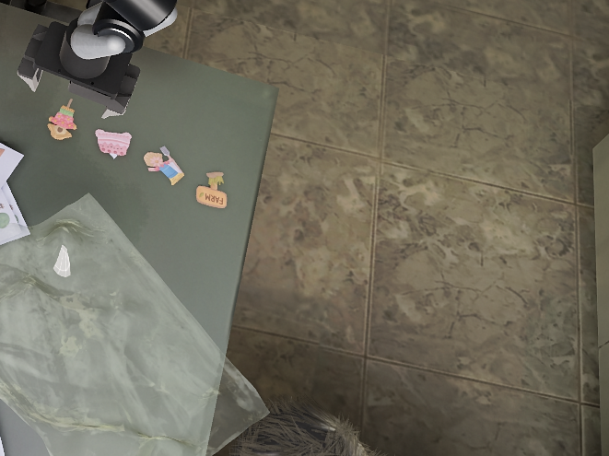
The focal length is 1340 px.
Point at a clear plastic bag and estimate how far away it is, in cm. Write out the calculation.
Location: (49, 337)
Edges: (19, 416), (170, 289)
Apparent span = √((170 − 19)² + (416 − 289)²) = 197 px
Real span ≈ 24.4 cm
Distance from the camera = focal length × real span ÷ apparent span = 1340 × 24.4 ÷ 197 = 166.0 cm
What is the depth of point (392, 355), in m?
2.512
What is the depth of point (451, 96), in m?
2.827
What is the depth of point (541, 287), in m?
2.652
